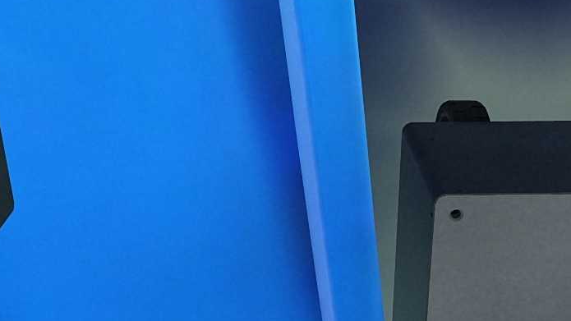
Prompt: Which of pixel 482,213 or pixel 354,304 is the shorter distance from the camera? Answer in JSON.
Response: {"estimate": "pixel 354,304"}

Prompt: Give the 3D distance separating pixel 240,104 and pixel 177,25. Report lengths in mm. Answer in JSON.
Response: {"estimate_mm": 42}

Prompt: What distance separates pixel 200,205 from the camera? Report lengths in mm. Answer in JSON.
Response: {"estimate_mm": 339}

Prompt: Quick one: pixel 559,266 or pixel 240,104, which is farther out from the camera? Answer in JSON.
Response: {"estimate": "pixel 559,266"}

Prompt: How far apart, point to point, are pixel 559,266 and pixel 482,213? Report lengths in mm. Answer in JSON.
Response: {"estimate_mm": 92}

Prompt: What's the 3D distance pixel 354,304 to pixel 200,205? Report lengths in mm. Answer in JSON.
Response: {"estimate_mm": 101}

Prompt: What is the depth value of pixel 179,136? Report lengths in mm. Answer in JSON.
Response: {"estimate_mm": 326}

